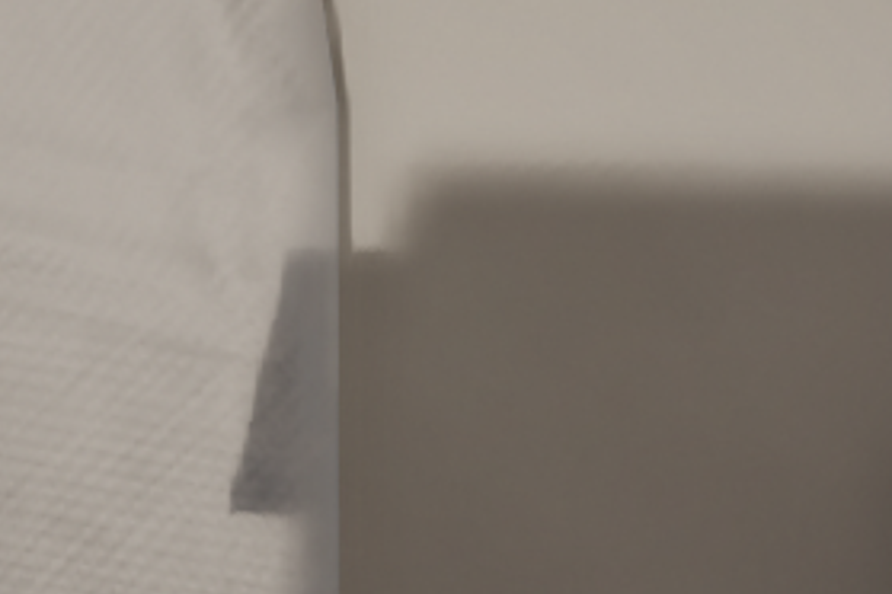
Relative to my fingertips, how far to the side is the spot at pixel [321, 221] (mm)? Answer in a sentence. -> In the left-right direction, the spot at pixel [321, 221] is displaced from the claw by 11 mm to the left.
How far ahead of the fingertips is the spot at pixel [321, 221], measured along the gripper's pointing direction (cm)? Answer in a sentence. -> Along where the gripper points, the separation between its tips and the spot at pixel [321, 221] is 4.5 cm.
